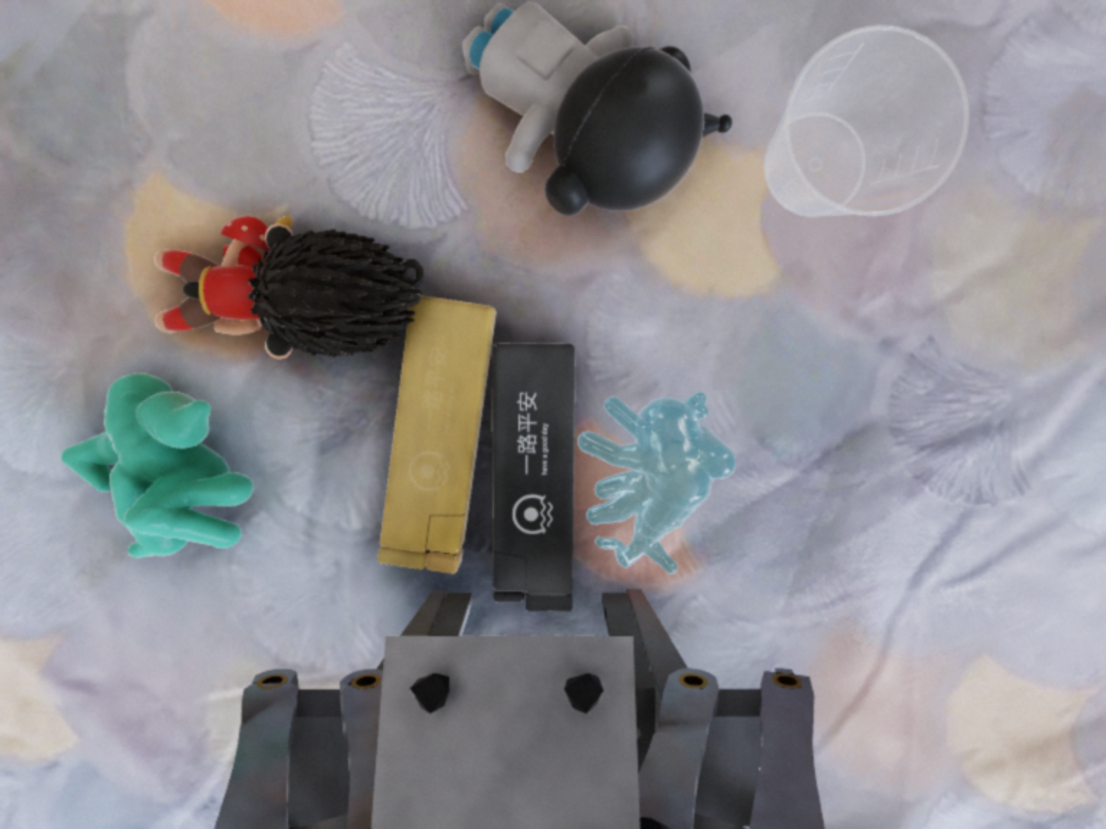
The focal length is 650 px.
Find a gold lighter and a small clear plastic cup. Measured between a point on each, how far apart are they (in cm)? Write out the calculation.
Gold lighter: at (439, 482), depth ~ 18.9 cm
Small clear plastic cup: at (893, 105), depth ~ 17.1 cm
Offset across the image ~ 15.9 cm
Depth offset = 18.9 - 17.1 = 1.8 cm
Total distance = sqrt(offset across the image**2 + depth offset**2) = sqrt(15.9**2 + 1.8**2) = 16.0 cm
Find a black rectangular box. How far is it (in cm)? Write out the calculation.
Position in the image: (543, 574)
Edges: (533, 342), (533, 611)
Span in pixels = 611 - 342 = 269 px
Real span ~ 8.0 cm
Distance from the camera = focal length * real span / span in pixels = 650 * 8.0 / 269 = 19.3 cm
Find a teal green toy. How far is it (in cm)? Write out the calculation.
Position in the image: (156, 478)
Edges: (107, 394), (219, 548)
Span in pixels = sqrt((219 - 107)**2 + (548 - 394)**2) = 190 px
Real span ~ 5.3 cm
Distance from the camera = focal length * real span / span in pixels = 650 * 5.3 / 190 = 18.1 cm
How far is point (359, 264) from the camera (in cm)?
16.9
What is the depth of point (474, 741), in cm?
6.7
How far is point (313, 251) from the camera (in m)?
0.169
